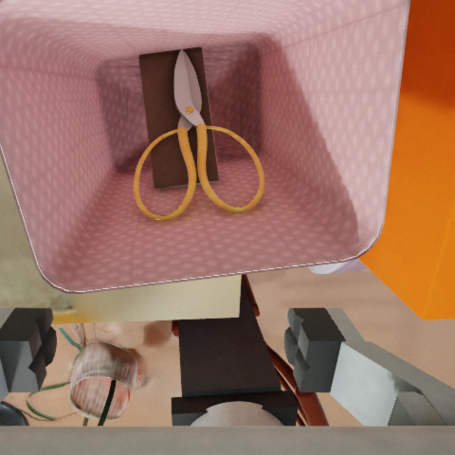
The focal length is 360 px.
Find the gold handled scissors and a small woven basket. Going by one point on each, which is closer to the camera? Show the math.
Gold handled scissors: at (186, 75), depth ≈ 38.1 cm
Small woven basket: at (90, 395), depth ≈ 146.3 cm
Comparison: 38.1 < 146.3
Closer: gold handled scissors
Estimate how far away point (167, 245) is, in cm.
28.7
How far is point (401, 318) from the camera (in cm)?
148.5
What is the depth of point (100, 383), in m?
1.532
